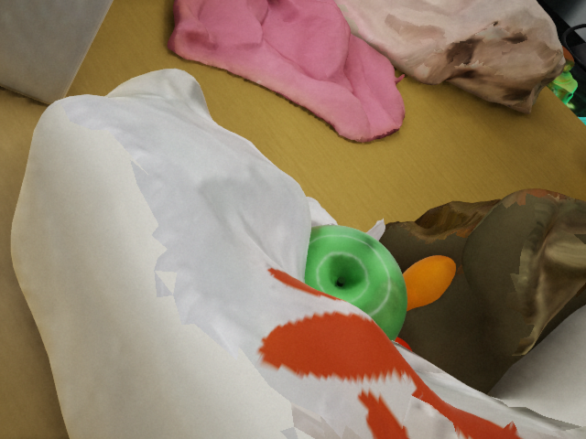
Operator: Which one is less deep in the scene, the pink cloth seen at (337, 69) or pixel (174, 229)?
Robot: pixel (174, 229)
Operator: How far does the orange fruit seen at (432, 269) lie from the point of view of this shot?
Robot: 21 in
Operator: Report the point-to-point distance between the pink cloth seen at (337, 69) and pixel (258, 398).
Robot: 19 in
